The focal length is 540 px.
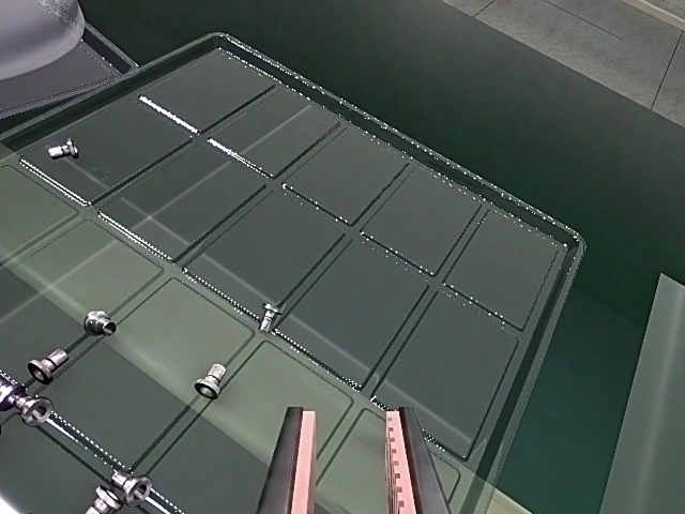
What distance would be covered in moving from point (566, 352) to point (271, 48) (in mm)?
252

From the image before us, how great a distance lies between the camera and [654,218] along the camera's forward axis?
33.0 cm

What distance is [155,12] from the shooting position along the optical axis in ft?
1.13

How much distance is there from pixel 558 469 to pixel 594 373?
0.05 m

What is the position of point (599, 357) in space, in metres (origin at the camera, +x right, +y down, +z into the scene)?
(0.118, 0.046, 0.250)

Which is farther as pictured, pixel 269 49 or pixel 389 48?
pixel 389 48

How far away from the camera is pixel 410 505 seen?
10.7 cm

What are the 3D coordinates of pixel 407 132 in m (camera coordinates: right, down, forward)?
(0.039, -0.075, 0.326)

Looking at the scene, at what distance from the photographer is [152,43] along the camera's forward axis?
322mm

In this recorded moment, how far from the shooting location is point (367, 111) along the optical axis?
330mm

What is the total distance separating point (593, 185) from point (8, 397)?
1.053 feet

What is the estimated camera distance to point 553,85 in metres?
0.41

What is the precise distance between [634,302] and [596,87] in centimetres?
21.8

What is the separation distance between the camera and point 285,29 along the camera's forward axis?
0.37 metres

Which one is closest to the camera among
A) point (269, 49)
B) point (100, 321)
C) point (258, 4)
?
point (100, 321)

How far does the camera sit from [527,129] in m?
0.36

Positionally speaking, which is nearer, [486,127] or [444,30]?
[486,127]
